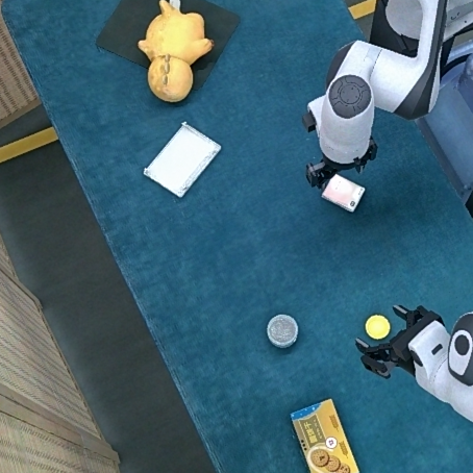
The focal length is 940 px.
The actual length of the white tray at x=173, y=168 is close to fourteen centimetres.
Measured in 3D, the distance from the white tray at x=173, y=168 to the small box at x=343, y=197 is thirty-seven centimetres.
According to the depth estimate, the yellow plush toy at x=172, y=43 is one hundred ninety-eight centimetres from the camera.
